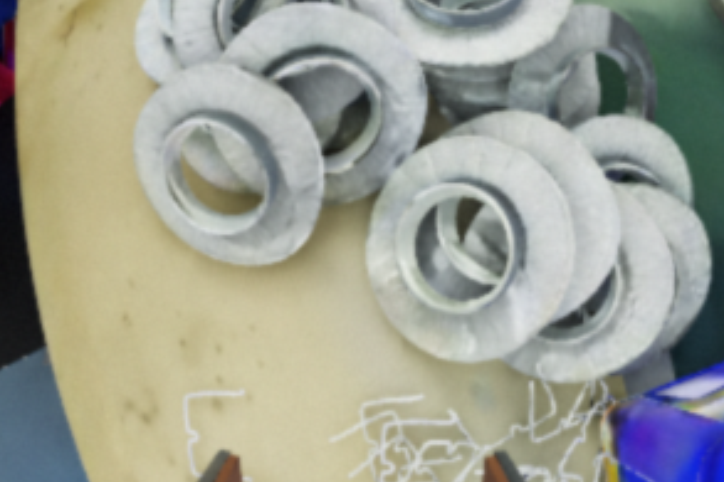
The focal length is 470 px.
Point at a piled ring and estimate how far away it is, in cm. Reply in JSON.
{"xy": [485, 176], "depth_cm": 24.2}
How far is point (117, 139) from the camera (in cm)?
30.3
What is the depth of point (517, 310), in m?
0.240
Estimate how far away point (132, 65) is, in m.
0.304
